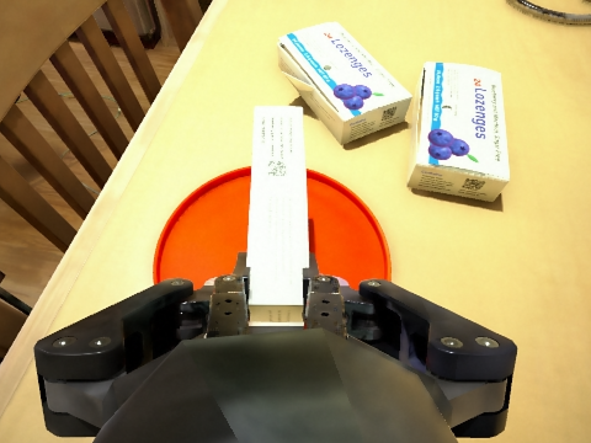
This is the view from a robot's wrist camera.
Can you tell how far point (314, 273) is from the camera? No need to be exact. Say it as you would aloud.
seven inches
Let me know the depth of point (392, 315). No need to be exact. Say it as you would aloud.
six inches
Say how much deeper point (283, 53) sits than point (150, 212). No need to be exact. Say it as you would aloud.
three inches
